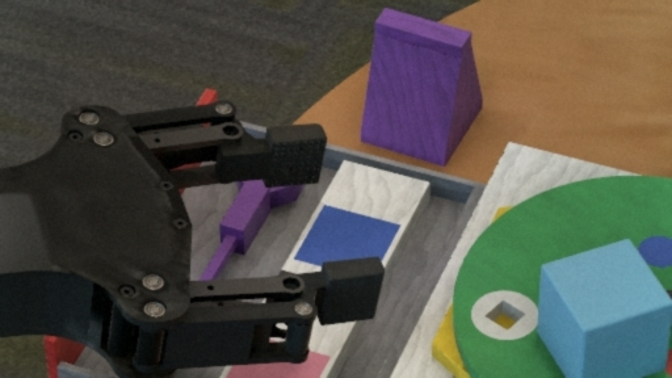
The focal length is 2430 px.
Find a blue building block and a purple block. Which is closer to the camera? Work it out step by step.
Blue building block: pixel (610, 316), depth ≈ 71.0 cm
Purple block: pixel (433, 70), depth ≈ 92.3 cm
Comparison: 71.0 < 92.3
Closer to the camera: blue building block
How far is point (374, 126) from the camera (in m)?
0.94
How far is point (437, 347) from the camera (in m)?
0.75
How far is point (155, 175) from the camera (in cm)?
69.5
